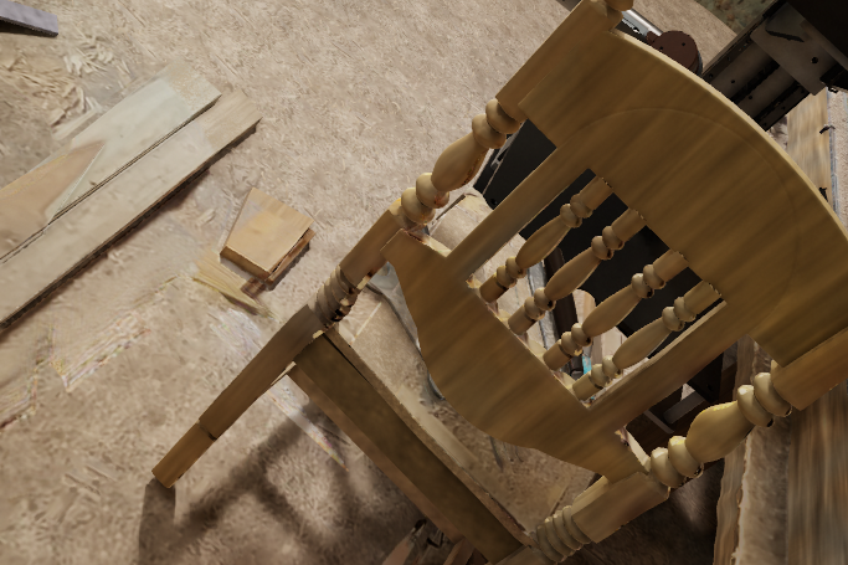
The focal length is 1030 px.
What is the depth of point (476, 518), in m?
1.13
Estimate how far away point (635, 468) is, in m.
1.02
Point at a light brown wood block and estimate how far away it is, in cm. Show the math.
Location: (266, 217)
Opposite edges: (234, 220), (289, 250)
Span in the image = √((289 − 234)² + (250 − 220)²) = 63 px
Actual span ≈ 10.1 cm
Distance from the camera = focal length × actual span ÷ span in the image = 1030 × 10.1 ÷ 63 = 165.1 cm
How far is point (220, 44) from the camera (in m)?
2.00
